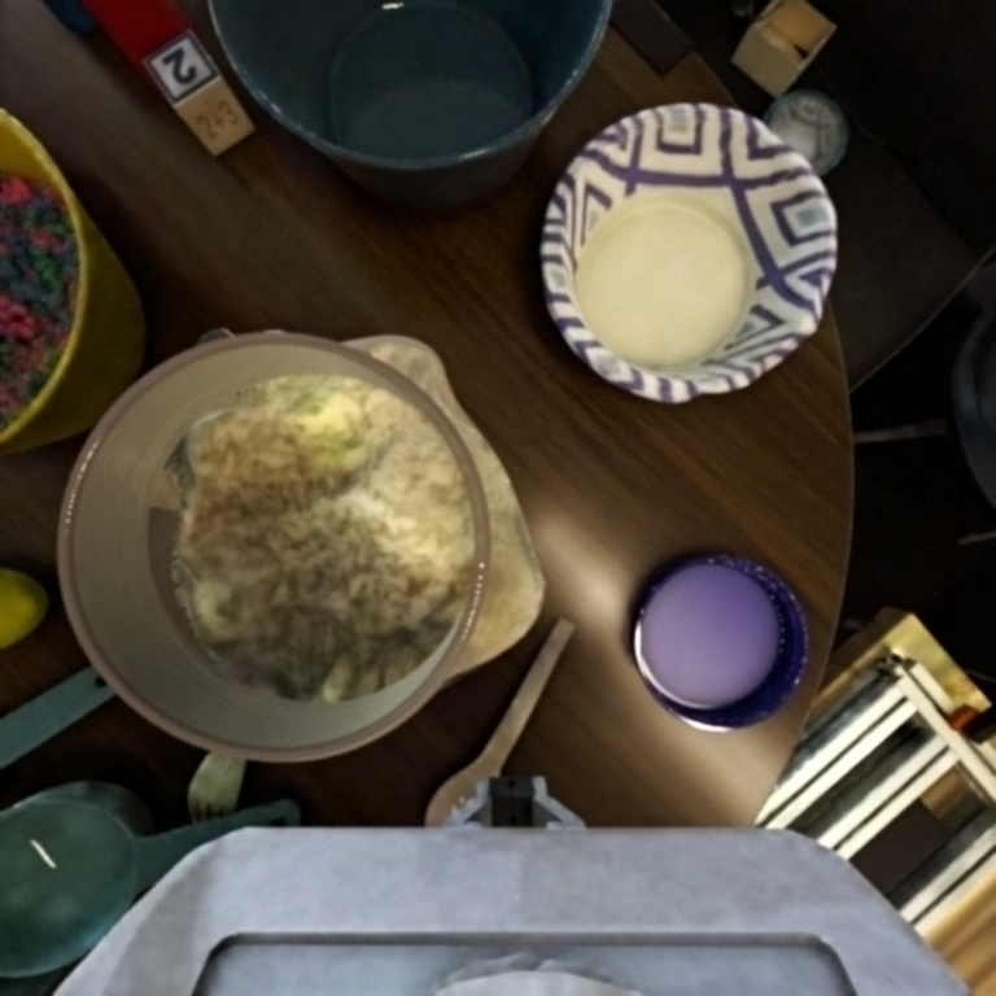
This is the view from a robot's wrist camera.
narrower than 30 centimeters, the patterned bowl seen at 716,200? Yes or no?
Yes.
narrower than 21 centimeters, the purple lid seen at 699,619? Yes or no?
Yes.
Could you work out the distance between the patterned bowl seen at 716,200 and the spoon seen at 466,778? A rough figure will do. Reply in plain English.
The spoon seen at 466,778 lies at a distance from the patterned bowl seen at 716,200 of about 36 centimeters.
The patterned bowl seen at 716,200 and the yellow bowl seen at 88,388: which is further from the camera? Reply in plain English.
Out of the patterned bowl seen at 716,200 and the yellow bowl seen at 88,388, the one further from the camera is the patterned bowl.
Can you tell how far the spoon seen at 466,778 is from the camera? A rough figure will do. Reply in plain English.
The depth of the spoon seen at 466,778 is 23 centimeters.
